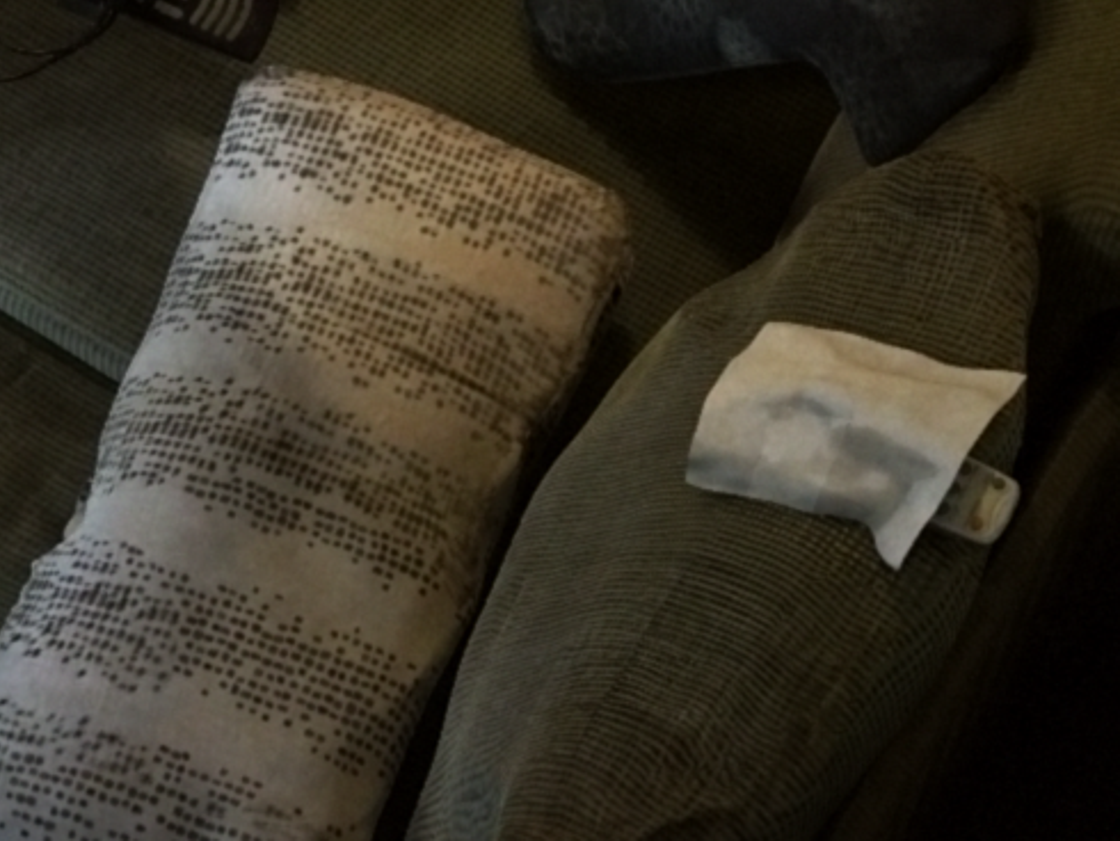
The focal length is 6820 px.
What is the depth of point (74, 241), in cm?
447.5
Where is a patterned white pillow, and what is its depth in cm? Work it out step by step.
Position in the image: (216, 643)
Endpoints: (100, 438), (475, 608)
Apparent span = sqrt((475 - 100)^2 + (608 - 438)^2) = 412 px
Actual span: about 25.8 cm
Distance = focal length * actual span / apparent span = 6820 * 25.8 / 412 = 427.1 cm
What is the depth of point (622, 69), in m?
4.490
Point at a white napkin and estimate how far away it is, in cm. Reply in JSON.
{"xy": [814, 458], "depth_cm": 398.2}
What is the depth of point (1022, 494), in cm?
441.4
